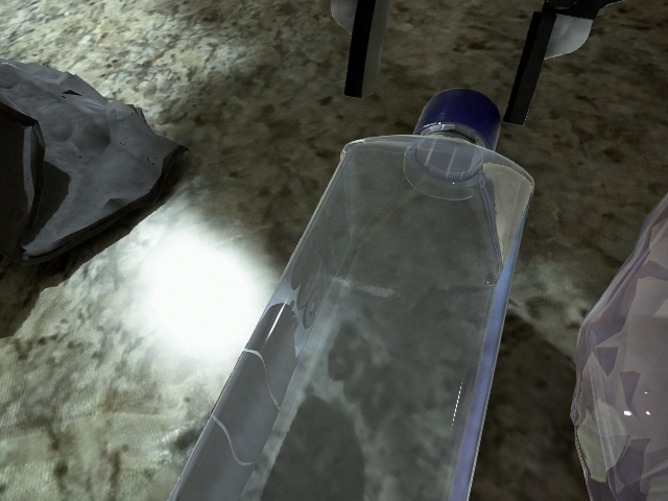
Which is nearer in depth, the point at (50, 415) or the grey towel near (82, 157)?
the point at (50, 415)
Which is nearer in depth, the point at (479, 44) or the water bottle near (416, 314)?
the water bottle near (416, 314)
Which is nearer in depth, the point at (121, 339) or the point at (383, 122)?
the point at (121, 339)
